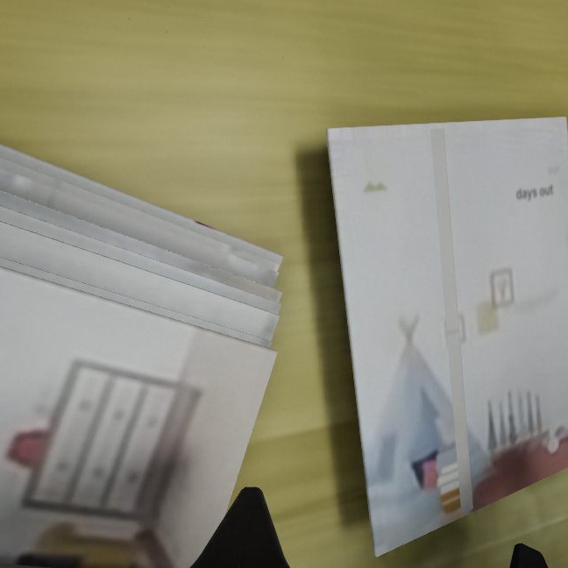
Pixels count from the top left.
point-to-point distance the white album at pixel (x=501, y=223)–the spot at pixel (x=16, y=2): 0.206m
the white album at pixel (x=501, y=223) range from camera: 0.203m
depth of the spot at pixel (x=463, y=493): 0.205m
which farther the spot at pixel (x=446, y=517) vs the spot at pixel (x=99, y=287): the spot at pixel (x=446, y=517)
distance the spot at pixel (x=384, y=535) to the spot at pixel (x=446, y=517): 0.034m
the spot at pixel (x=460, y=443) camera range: 0.203m
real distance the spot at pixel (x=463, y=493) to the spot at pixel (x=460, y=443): 0.024m
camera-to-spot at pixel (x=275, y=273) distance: 0.182m
